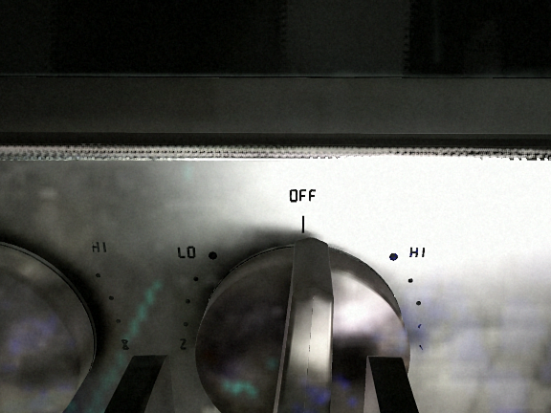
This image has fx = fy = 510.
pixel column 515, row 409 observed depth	13.7 centimeters.
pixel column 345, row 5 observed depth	12.4 centimeters.
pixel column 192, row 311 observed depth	13.2 centimeters.
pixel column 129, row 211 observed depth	12.4 centimeters.
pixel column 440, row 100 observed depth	12.0 centimeters.
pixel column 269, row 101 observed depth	12.2 centimeters.
